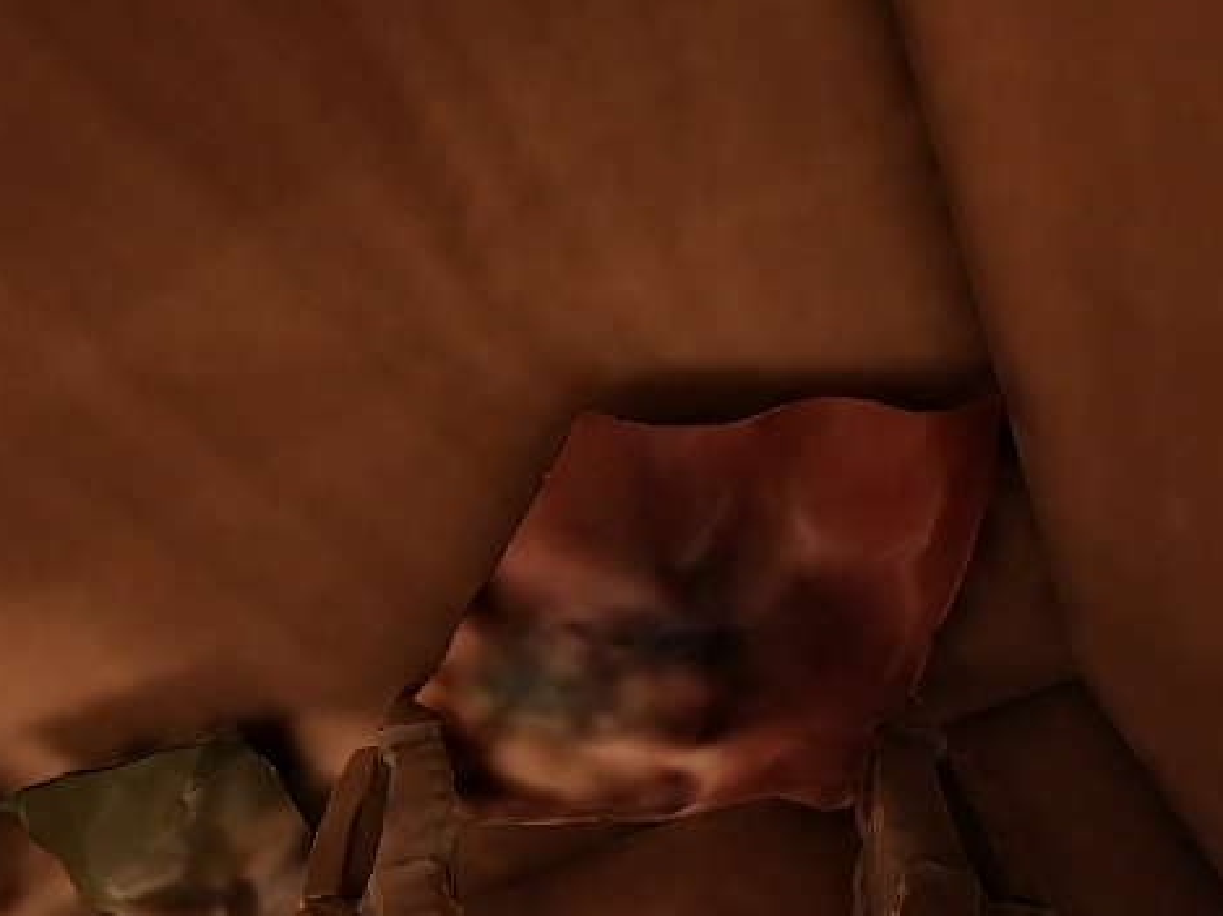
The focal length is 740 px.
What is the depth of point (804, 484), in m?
0.103
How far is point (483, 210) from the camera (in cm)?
8.9
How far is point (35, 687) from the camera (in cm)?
13.5
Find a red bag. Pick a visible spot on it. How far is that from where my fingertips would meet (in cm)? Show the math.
Where the fingertips would meet: at (653, 710), depth: about 14.9 cm
Red bag: at (783, 546), depth: about 10.5 cm
Ahead = object depth - fingertip depth = 10.5 - 14.9 = -4.4 cm
Right of the fingertips: about 1.6 cm
Down from the fingertips: about -3.6 cm
Total distance = sqrt(ahead^2 + right^2 + down^2) = sqrt((-4.4)^2 + 1.6^2 + (-3.6)^2) = 5.9 cm
